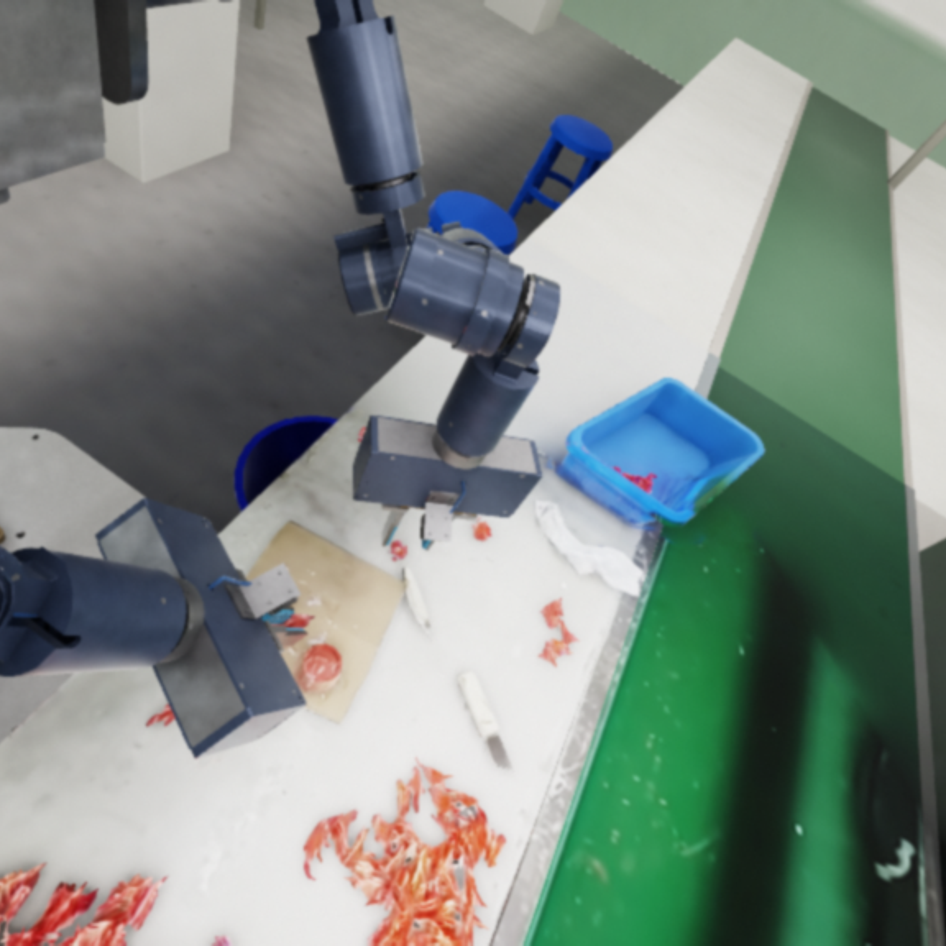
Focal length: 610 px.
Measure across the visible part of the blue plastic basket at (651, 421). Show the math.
Physical span ≈ 18.1 cm
Edge pixels: (616, 404), (704, 505)
Span in pixels = √((704 - 616)² + (505 - 404)²) = 134 px
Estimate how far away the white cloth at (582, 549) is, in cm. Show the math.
Physical span ≈ 15.6 cm
Edge pixels: (535, 514), (638, 590)
Span in pixels = √((638 - 535)² + (590 - 514)²) = 128 px
Depth = focal length × physical span / span in pixels = 610 × 15.6 / 128 = 74.3 cm
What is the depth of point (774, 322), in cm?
136.7
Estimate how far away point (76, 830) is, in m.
0.46
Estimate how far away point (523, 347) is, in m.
0.42
